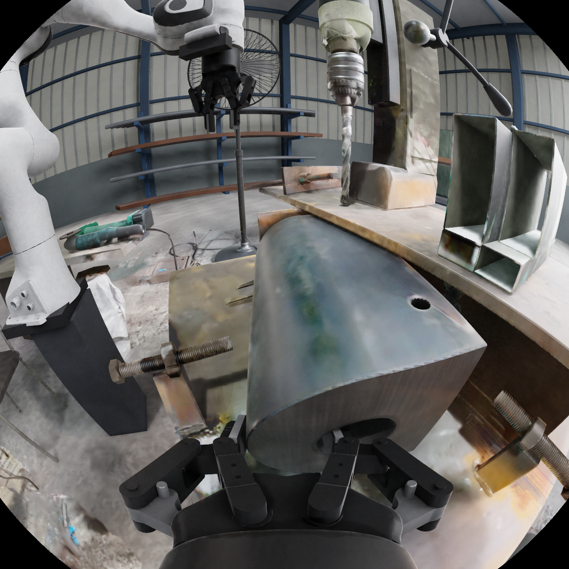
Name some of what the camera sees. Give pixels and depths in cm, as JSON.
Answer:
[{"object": "rusty metal bracket", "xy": [298, 181], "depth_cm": 42.8}, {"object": "threaded metal bolt", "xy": [117, 373], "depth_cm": 19.2}, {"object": "rectangular metal tubes", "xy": [481, 185], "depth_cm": 16.6}, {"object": "angle grinder", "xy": [131, 231], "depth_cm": 69.8}, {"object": "drill press", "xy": [398, 103], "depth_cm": 26.6}, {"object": "dark round base stand", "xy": [226, 252], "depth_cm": 164.1}]

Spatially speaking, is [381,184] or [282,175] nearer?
[381,184]

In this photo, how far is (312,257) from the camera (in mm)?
220

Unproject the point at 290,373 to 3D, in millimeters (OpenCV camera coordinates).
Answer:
(3, 46, 122)

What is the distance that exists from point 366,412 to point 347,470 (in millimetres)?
43

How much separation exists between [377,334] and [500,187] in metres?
0.146

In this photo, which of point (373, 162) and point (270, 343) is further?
point (373, 162)

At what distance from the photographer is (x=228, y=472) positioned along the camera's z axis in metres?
0.080

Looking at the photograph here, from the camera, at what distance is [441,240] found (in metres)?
0.171

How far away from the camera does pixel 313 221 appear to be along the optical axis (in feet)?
1.052

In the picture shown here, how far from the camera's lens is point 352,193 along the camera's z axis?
1.217ft

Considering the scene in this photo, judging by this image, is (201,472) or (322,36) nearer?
(201,472)

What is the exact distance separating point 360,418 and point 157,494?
112 millimetres

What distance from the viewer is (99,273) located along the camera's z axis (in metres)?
0.802

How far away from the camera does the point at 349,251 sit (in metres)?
0.223

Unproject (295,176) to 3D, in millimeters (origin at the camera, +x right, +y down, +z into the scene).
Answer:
(20, -198, 420)

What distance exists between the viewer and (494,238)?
0.468 feet
